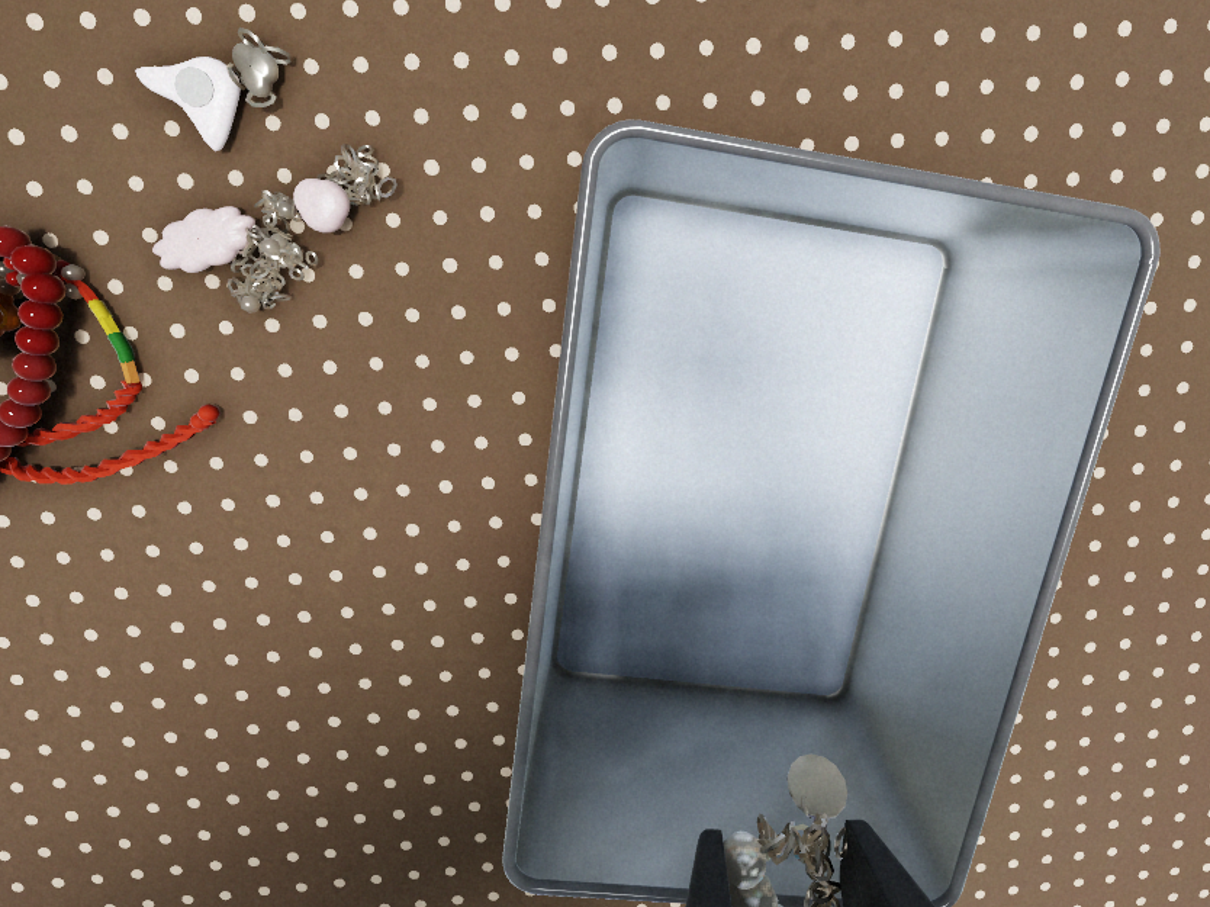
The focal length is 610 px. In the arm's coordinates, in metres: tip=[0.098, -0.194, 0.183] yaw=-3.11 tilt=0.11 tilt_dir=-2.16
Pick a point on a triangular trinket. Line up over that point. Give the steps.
Triangular trinket: at (180, 83)
Spot straight below the gripper: (711, 585)
Offset right in the image ≈ -0.128 m
Offset up in the image ≈ 0.137 m
Image right, in the arm's axes = (cos(yaw), sin(yaw)) = (cos(-3.11), sin(-3.11)) = (-1.000, -0.032)
Image up, in the arm's axes = (-sin(yaw), cos(yaw)) = (0.032, -1.000)
Move = offset right × image right + offset up × image up = -0.128 × (-1.000, -0.032) + 0.137 × (0.032, -1.000) = (0.132, -0.133) m
Goal = tip + move = (0.098, -0.194) + (0.132, -0.133) = (0.230, -0.327) m
Length of the move = √(0.132² + (-0.133)²) = 0.187 m
Lined up before the move (within 0.02 m)? 0.187 ≥ 0.02, so no
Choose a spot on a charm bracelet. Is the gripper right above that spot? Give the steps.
Charm bracelet: at (321, 199)
Spot straight below the gripper: (711, 585)
Offset right in the image ≈ -0.098 m
Offset up in the image ≈ 0.110 m
Image right, in the arm's axes = (cos(yaw), sin(yaw)) = (cos(-3.11), sin(-3.11)) = (-1.000, -0.032)
Image up, in the arm's axes = (-sin(yaw), cos(yaw)) = (0.032, -1.000)
Move = offset right × image right + offset up × image up = -0.098 × (-1.000, -0.032) + 0.110 × (0.032, -1.000) = (0.102, -0.107) m
Goal = tip + move = (0.098, -0.194) + (0.102, -0.107) = (0.200, -0.301) m
Length of the move = √(0.102² + (-0.107)²) = 0.148 m
Lined up (within 0.02 m)? 0.148 ≥ 0.02, so no
